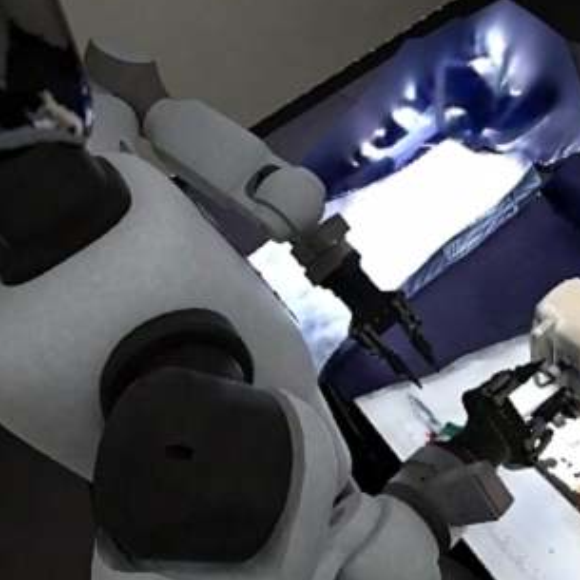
Please tell me the depth of point column 537, row 295 as seen from the camera. Reply in plain English.
Answer: Close to 102.1 cm.
Please tell me the depth of point column 145, row 398 as seen from the camera. Reply in plain English.
Answer: Close to 32.2 cm.
Please tell me the depth of point column 267, row 227 as seen from the camera. Reply in plain English.
Answer: Close to 81.7 cm.
Please tell me the depth of point column 487, row 179 as seen from the camera. Reply in plain English.
Answer: Close to 121.4 cm.
Please tell me the depth of point column 297, row 483 as seen from the camera. Reply in plain English.
Answer: Close to 32.8 cm.
Please tell me the depth of point column 364, row 227 as seen from the camera. Reply in plain English.
Answer: Close to 129.2 cm.
